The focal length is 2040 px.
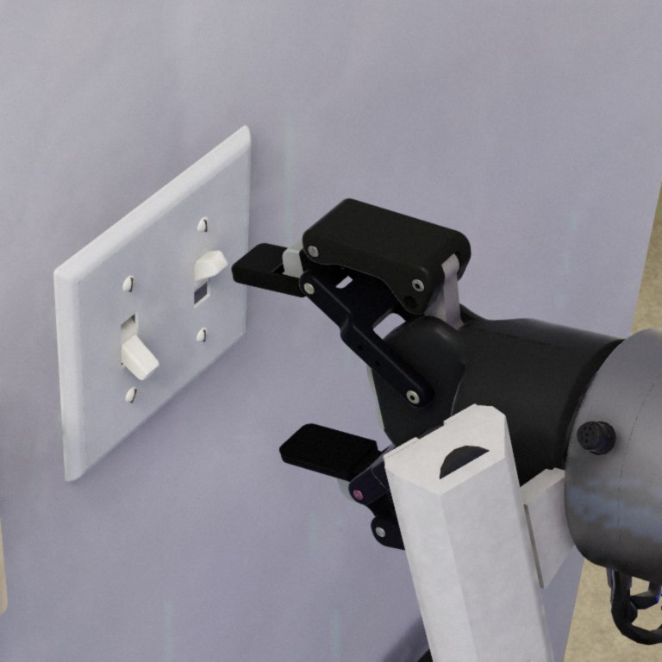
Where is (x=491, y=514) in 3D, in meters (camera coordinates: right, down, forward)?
(0.053, 0.060, 0.670)

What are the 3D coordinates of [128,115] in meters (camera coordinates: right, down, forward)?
(-0.074, -0.079, 0.747)

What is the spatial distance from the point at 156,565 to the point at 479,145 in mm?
271

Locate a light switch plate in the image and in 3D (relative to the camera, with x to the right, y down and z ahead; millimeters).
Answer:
(140, 246), at (-73, -32, 785)

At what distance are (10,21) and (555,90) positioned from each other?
475 mm

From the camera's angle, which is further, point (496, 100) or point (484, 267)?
point (484, 267)

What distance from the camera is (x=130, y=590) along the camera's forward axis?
0.92 m

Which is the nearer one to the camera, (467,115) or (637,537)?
(637,537)

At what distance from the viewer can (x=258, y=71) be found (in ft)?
2.67

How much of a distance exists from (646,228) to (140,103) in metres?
0.63

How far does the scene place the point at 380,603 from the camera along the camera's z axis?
121.1cm

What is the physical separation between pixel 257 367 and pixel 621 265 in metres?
0.44

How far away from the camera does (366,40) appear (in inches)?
34.56

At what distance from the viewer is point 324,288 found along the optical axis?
2.531ft

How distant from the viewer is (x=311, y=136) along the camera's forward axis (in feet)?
2.87

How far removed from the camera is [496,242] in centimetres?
110.8

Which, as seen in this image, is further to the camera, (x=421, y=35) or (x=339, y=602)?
(x=339, y=602)

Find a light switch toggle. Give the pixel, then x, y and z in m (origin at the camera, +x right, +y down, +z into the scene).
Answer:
(140, 357), at (-0.075, 0.010, 0.809)

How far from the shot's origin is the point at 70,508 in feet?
2.76
